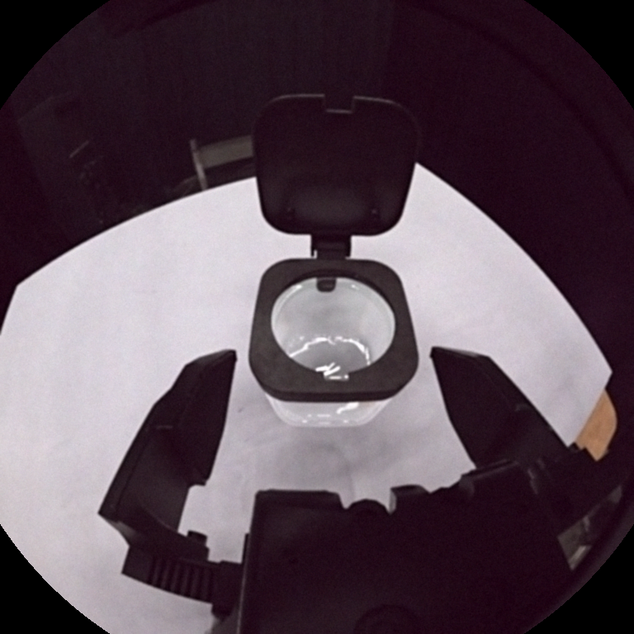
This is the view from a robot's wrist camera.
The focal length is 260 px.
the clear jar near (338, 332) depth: 19.7 centimeters.
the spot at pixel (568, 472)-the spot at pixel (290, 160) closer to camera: The spot at pixel (568, 472).
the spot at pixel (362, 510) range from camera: 2.4 centimeters.
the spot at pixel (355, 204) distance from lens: 12.5 centimeters.
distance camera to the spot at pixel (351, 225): 13.7 centimeters.
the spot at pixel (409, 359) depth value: 10.6 centimeters.
